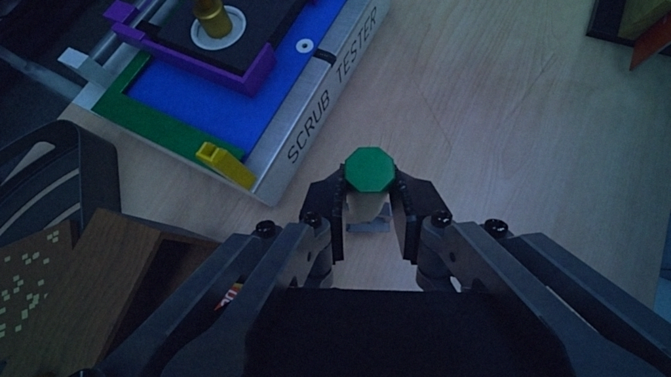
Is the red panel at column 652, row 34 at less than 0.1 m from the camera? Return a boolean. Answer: False
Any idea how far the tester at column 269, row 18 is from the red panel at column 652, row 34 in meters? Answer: 0.346 m
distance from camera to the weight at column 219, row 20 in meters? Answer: 0.207 m
